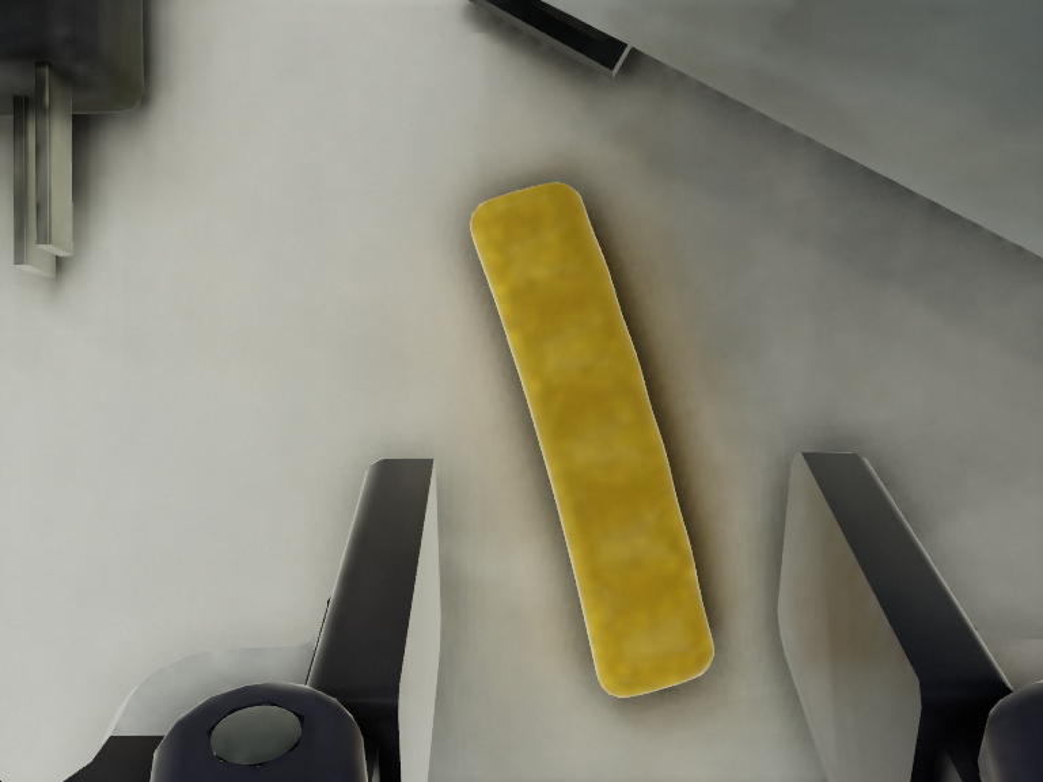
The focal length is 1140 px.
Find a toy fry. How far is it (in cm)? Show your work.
Location: (553, 254)
Endpoints: (524, 188), (666, 687)
Size in pixels = √((666 - 524)² + (687 - 188)²) = 519 px
Physical size ≈ 5.2 cm
Depth = focal length × physical size / size in pixels = 1140 × 5.2 / 519 = 11.4 cm
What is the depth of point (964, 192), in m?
0.09
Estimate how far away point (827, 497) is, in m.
0.10
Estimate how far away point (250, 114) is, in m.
0.13
